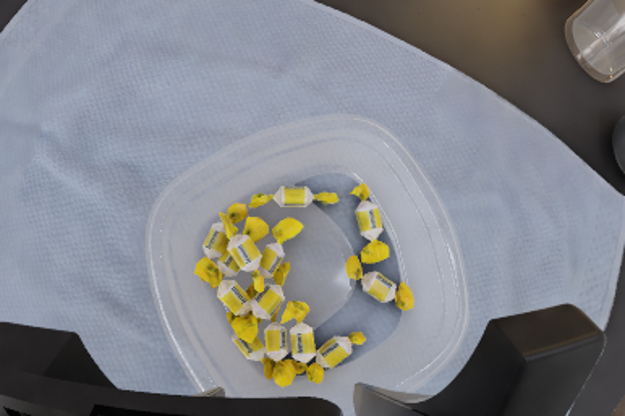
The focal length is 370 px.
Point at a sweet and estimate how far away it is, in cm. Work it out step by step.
Position in the image: (242, 246)
Edge pixels: (218, 213), (263, 281)
Size in pixels = √((263 - 218)² + (281 - 213)²) = 82 px
Actual size ≈ 5.2 cm
Distance from the camera = focal length × actual size / size in pixels = 370 × 5.2 / 82 = 23.5 cm
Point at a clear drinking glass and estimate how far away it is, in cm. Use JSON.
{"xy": [596, 36], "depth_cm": 25.6}
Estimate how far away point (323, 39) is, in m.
0.28
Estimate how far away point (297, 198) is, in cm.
24.1
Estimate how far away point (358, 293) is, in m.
0.24
